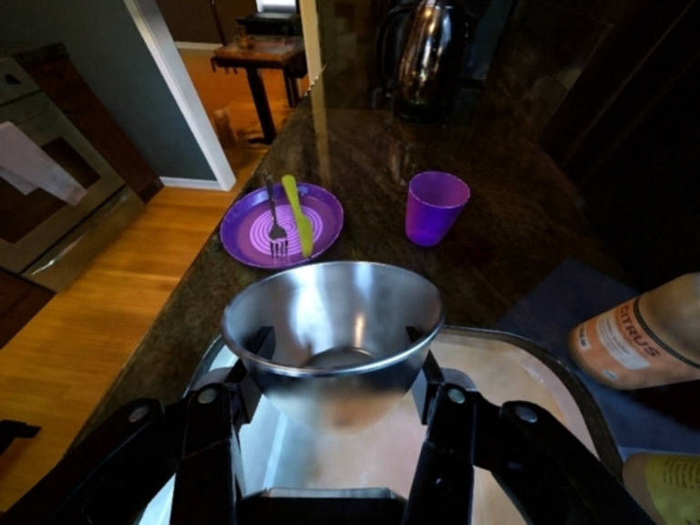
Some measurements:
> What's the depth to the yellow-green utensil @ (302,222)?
36.0 centimeters
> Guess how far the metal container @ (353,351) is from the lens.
14.2 centimeters
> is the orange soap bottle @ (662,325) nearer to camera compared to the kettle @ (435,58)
Yes
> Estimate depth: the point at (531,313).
28.4 centimeters
